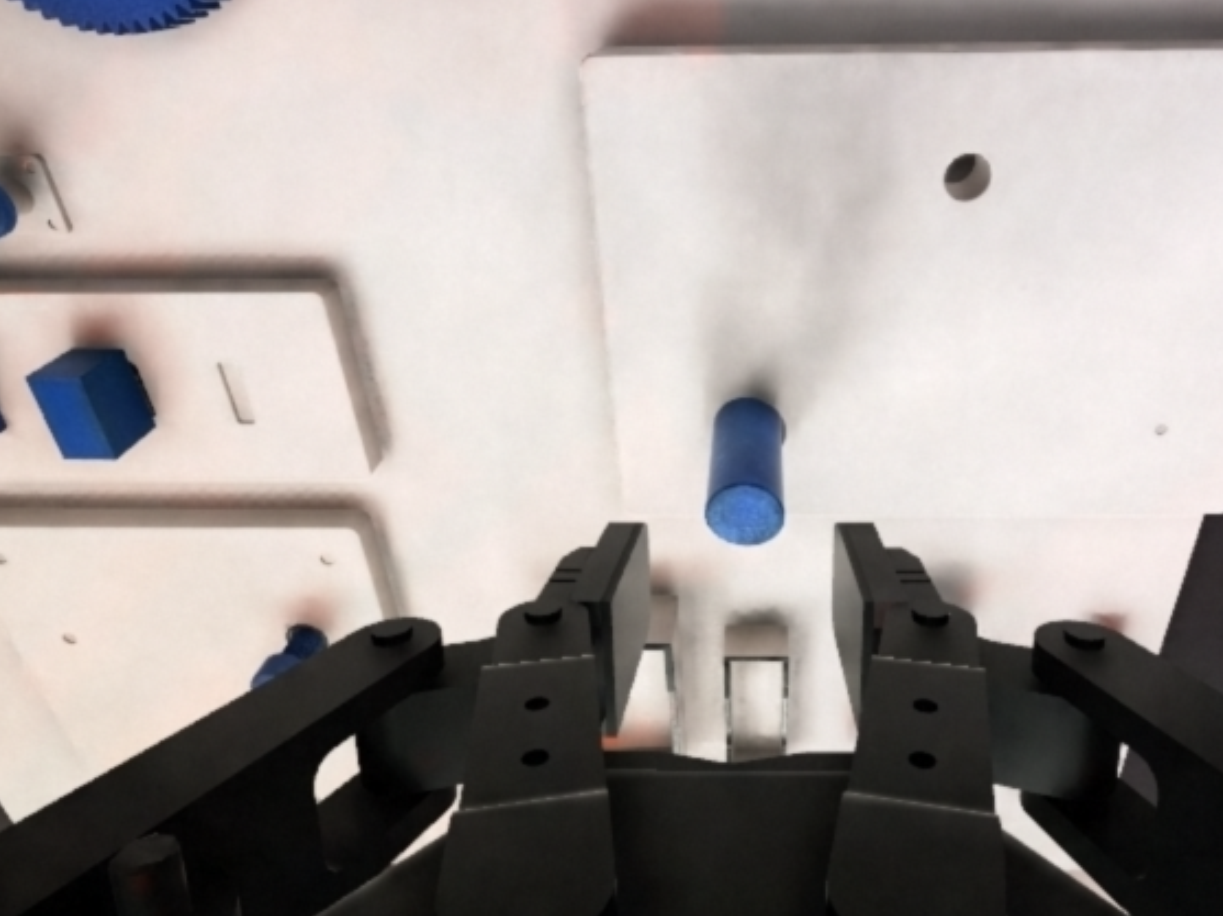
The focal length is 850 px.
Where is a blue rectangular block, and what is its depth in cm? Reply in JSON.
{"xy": [75, 407], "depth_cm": 18.8}
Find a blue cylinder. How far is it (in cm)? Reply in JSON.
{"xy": [745, 506], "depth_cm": 16.7}
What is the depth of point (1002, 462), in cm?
20.3
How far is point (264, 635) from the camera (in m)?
0.24
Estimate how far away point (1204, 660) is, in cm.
26.1
